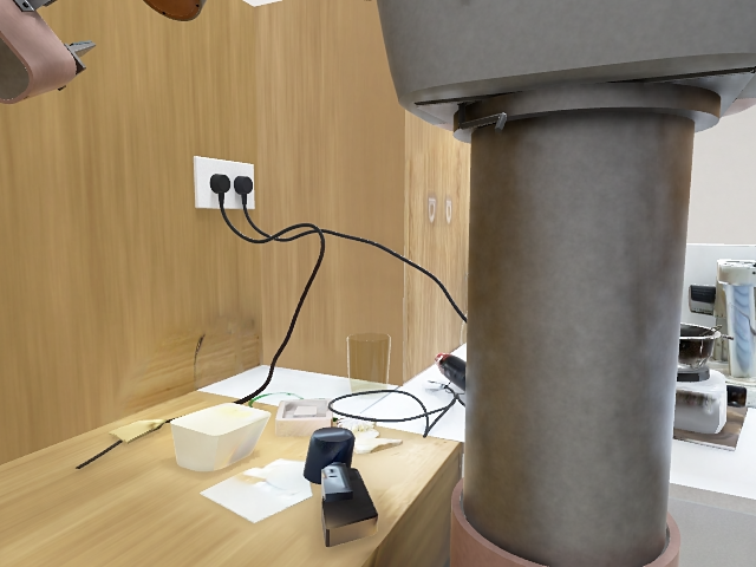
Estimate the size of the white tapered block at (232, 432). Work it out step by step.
Real size ≈ 11.2 cm
Opposite edges: (174, 450), (266, 422)
Size in the image = sqrt((266 - 174)^2 + (450 - 422)^2) = 96 px
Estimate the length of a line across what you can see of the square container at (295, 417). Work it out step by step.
Real size ≈ 8.0 cm
Opposite edges: (275, 418), (332, 416)
Size in the image = sqrt((332 - 275)^2 + (418 - 416)^2) = 57 px
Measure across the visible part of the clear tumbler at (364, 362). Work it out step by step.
Real size ≈ 7.1 cm
Opposite edges: (347, 362), (389, 362)
Size in the image = 389 - 347 = 42 px
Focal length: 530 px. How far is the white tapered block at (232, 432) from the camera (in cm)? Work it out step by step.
Depth = focal length * real size / size in the image = 530 * 11.2 / 96 = 61.8 cm
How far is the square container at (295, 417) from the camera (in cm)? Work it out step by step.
Depth = focal length * real size / size in the image = 530 * 8.0 / 57 = 74.4 cm
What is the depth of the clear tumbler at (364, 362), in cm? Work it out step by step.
Depth = focal length * real size / size in the image = 530 * 7.1 / 42 = 89.6 cm
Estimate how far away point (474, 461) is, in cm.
41.1
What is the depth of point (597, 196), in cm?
33.2
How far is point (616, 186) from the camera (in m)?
0.330
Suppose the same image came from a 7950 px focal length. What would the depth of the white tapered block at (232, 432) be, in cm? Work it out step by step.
Depth = focal length * real size / size in the image = 7950 * 11.2 / 96 = 927.5 cm
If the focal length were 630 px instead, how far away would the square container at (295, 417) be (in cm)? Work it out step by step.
Depth = focal length * real size / size in the image = 630 * 8.0 / 57 = 88.4 cm
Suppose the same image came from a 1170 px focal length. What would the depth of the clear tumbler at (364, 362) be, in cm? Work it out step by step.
Depth = focal length * real size / size in the image = 1170 * 7.1 / 42 = 197.8 cm
